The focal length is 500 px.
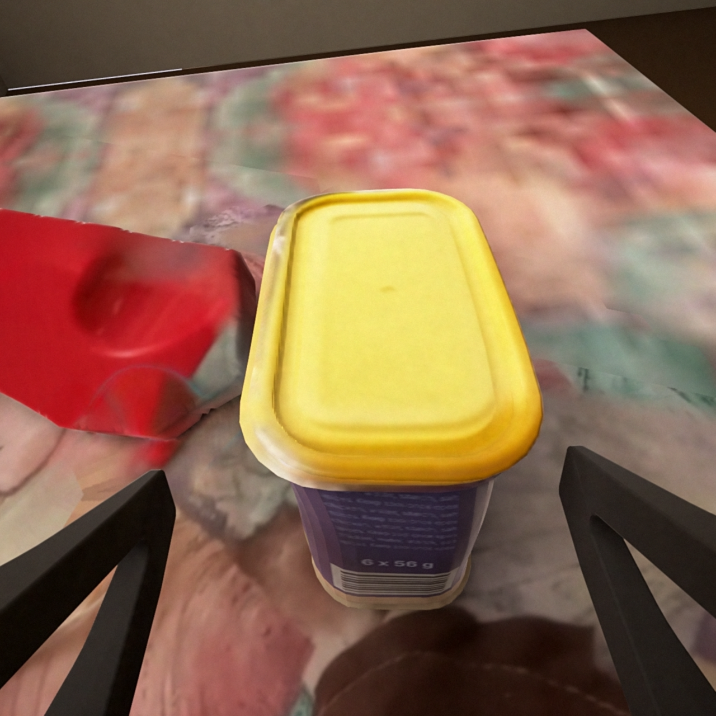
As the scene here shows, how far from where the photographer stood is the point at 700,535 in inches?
2.73

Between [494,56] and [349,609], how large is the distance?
0.46 meters

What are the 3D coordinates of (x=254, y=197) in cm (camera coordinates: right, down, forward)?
(-6.7, -10.4, 32.3)

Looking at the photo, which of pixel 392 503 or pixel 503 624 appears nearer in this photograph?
pixel 392 503

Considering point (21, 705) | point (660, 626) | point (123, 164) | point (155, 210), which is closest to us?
point (660, 626)

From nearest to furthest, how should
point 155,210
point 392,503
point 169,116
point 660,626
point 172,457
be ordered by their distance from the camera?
point 660,626 → point 392,503 → point 172,457 → point 155,210 → point 169,116

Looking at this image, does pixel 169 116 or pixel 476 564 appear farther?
pixel 169 116

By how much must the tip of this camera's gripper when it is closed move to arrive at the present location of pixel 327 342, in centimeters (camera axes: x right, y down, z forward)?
(-0.9, -3.1, 0.4)

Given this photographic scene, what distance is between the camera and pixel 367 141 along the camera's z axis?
0.36m

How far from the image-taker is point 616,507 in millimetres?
89

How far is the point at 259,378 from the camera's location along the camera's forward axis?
0.11 metres

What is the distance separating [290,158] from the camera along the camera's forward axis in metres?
0.35

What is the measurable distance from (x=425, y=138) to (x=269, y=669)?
13.10 inches

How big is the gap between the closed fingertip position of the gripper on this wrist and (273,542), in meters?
0.09

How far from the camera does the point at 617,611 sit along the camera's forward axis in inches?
3.59

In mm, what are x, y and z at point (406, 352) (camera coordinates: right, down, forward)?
(11, -1, 115)

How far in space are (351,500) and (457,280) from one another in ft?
0.21

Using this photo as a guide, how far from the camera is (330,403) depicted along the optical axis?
10.4 cm

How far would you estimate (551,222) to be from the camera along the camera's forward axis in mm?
294

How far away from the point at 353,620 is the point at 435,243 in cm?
12.6

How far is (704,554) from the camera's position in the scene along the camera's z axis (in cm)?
6.8

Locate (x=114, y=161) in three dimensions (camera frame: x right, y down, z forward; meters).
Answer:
(-0.173, -0.139, 0.354)

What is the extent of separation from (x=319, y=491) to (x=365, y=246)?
72mm

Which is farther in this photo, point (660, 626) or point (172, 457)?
point (172, 457)

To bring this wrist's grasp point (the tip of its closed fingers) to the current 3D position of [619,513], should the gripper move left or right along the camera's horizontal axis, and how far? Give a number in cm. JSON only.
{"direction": "right", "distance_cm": 4.5}

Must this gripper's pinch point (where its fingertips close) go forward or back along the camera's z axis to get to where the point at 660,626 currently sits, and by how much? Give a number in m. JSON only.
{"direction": "back", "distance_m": 0.025}

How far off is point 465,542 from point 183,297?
0.16 meters
